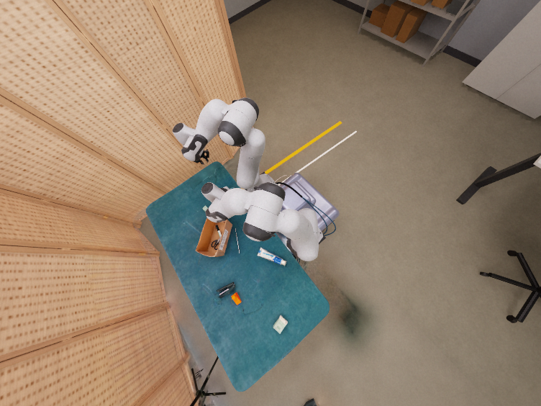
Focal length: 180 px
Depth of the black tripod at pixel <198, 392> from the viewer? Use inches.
52.2
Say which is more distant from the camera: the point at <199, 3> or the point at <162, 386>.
point at <162, 386>
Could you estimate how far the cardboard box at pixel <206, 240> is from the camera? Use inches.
47.1
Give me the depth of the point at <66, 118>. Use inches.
42.5
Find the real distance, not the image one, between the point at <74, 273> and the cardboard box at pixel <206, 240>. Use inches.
33.9
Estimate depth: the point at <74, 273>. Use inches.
44.8
